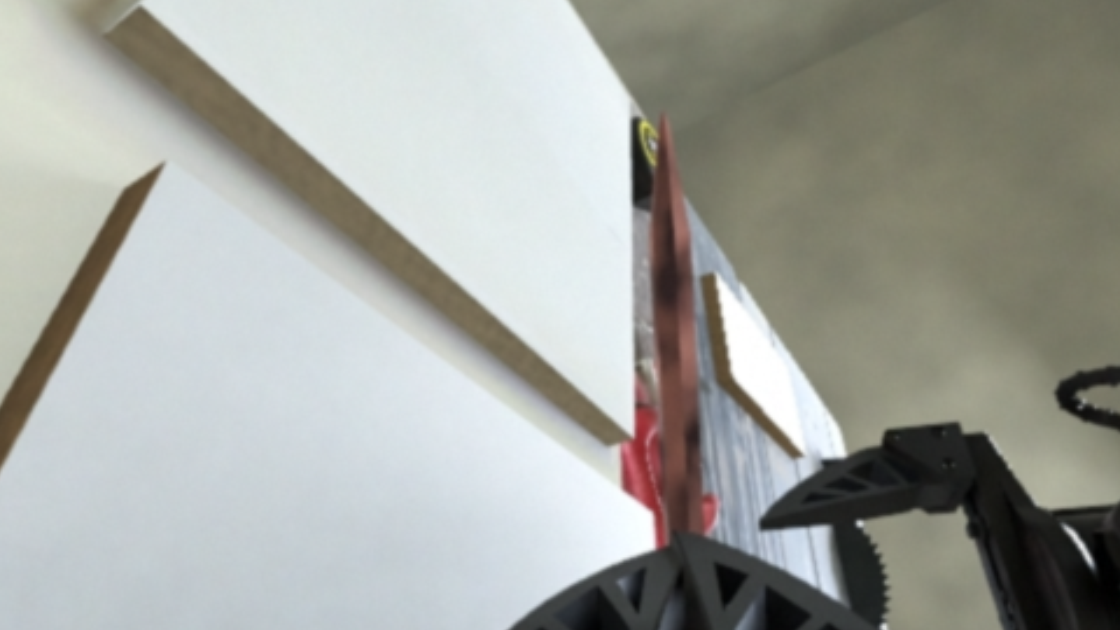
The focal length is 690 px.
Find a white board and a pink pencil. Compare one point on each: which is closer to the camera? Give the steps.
White board: at (747, 383), depth: about 67.5 cm
Pink pencil: at (675, 267), depth: about 11.0 cm
Depths: 11.0 < 67.5
Closer to the camera: pink pencil
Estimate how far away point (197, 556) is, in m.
0.135
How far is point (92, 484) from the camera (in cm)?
12.3
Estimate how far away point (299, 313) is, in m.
0.176
